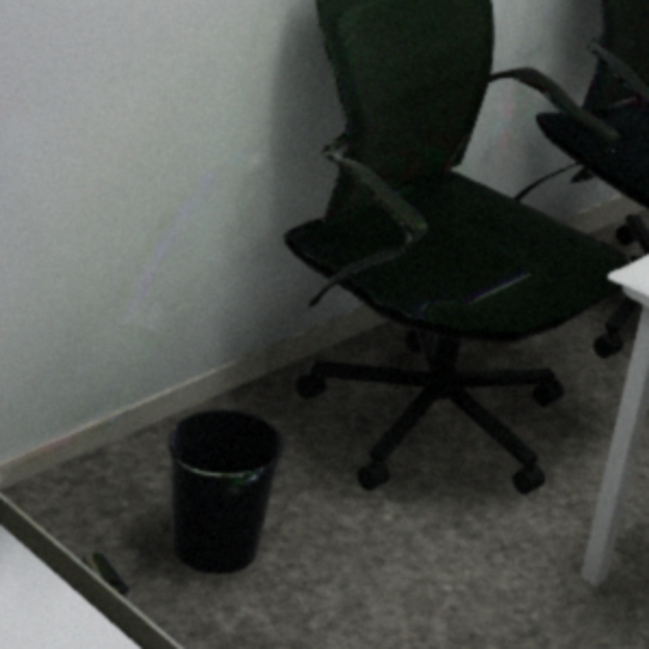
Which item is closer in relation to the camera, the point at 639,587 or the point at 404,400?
the point at 639,587

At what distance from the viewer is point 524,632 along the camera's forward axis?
12.496 ft

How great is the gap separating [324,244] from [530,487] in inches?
26.18

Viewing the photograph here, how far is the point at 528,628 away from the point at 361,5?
1252 millimetres

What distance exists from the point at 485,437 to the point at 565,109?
0.729 metres

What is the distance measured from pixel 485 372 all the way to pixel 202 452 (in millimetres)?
737

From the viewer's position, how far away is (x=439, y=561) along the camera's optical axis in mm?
3959

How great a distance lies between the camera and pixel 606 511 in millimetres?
3847

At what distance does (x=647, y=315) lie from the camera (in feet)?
11.824

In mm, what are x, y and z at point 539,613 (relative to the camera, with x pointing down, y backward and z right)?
(559, -3860, 416)

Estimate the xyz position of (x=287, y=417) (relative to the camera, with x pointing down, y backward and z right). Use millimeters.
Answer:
(201, -4303, -79)

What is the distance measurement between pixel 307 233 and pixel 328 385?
18.57 inches

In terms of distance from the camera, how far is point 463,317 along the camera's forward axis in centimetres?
388.1

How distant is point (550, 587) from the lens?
3.928 metres

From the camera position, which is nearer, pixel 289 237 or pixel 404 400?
pixel 289 237

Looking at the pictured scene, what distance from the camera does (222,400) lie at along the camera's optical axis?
4.330 metres

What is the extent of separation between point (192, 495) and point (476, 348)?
1068 millimetres

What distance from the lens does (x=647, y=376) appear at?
3665mm

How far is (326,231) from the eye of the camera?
4.083 meters

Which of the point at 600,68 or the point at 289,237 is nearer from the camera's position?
the point at 289,237

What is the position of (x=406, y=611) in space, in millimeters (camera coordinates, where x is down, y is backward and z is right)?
(549, -3826, 158)
